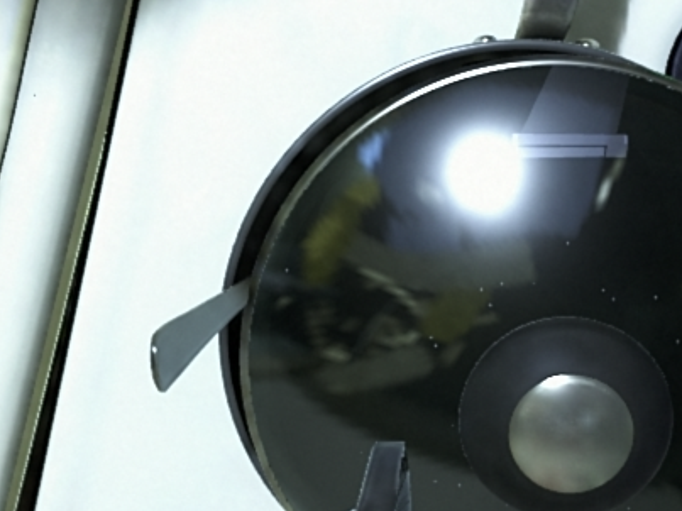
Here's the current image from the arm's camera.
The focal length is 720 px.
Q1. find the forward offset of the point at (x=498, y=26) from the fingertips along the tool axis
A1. 18.1 centimeters

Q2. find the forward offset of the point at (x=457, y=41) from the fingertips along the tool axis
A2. 18.0 centimeters

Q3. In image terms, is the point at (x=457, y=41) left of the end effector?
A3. yes

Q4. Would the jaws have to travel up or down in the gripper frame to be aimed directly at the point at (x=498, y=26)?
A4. up

